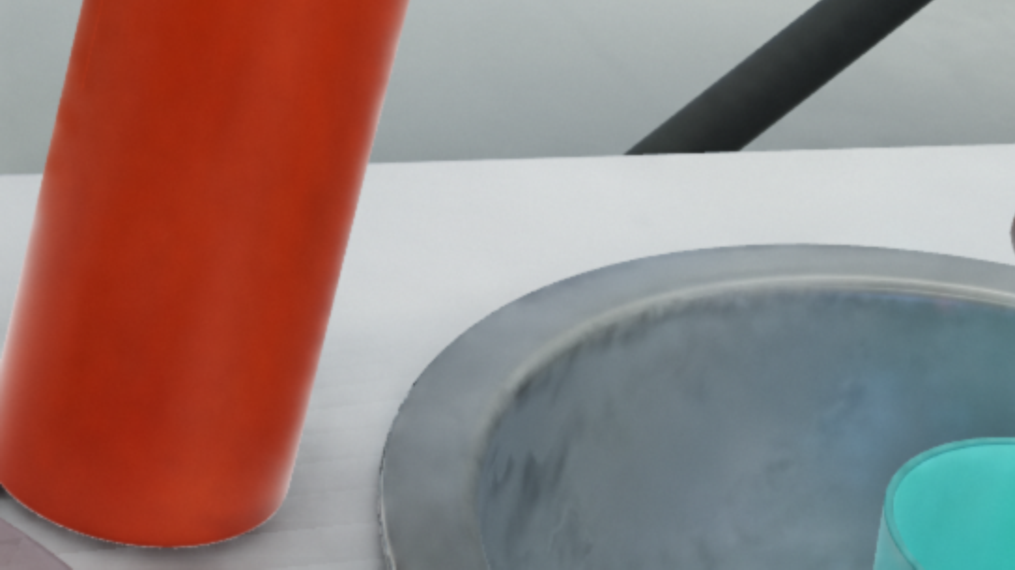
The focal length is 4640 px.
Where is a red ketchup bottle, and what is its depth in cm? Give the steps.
Pixel: (195, 256)
Endpoints: (50, 142), (355, 217)
Apparent size = sqrt((355 - 50)^2 + (217 - 142)^2) = 314 px
Real size: about 3.4 cm
Distance = focal length * real size / apparent size = 4640 * 3.4 / 314 = 50.2 cm
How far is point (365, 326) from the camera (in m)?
0.573
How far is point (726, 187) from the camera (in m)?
0.630
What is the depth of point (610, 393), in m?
0.586
